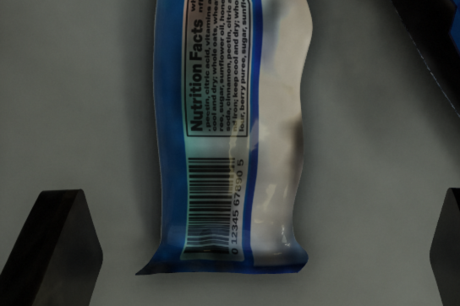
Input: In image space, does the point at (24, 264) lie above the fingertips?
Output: No
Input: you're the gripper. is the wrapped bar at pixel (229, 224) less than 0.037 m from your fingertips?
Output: No
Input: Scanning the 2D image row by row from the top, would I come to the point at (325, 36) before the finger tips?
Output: Yes
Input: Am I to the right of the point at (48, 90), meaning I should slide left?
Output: Yes
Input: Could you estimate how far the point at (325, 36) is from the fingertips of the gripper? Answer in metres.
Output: 0.09 m
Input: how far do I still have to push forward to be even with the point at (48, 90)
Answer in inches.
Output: 2 in
